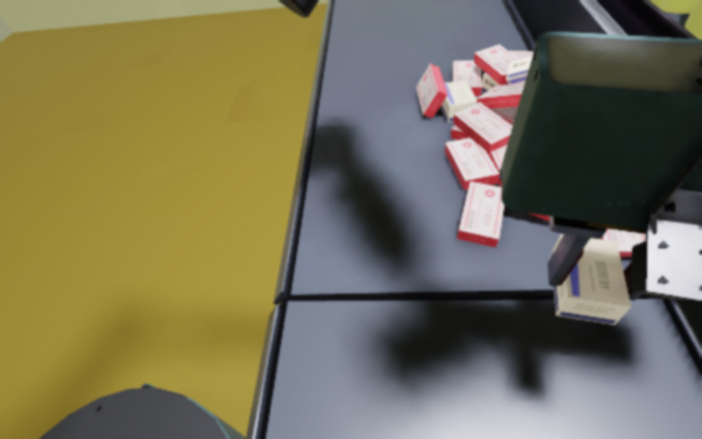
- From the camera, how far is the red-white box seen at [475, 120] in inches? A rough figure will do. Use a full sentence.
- From the lens, the red-white box seen at [475, 120] is about 18 in away.
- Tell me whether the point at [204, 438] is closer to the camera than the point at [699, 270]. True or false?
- False
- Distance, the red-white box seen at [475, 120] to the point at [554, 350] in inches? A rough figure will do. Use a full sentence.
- Taking depth into account, the red-white box seen at [475, 120] and the point at [554, 350] are 11 in apart.
